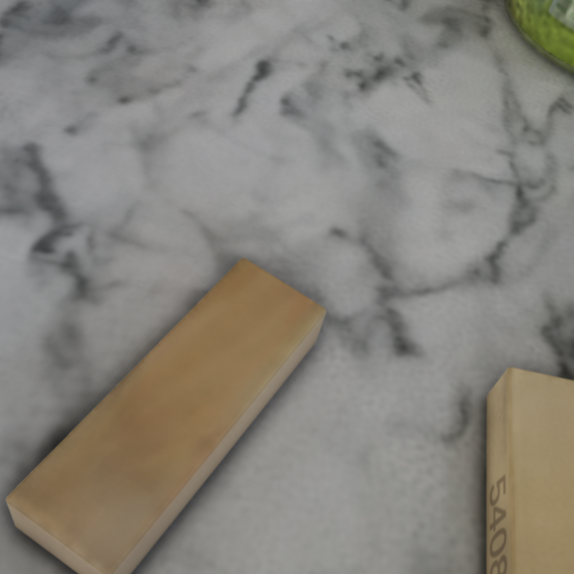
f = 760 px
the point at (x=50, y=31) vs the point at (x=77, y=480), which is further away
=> point at (x=50, y=31)
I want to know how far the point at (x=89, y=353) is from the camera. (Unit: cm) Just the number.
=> 17.9
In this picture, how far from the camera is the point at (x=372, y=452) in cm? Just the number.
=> 17.5
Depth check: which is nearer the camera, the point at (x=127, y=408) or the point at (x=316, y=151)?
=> point at (x=127, y=408)
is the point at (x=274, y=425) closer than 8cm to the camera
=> no
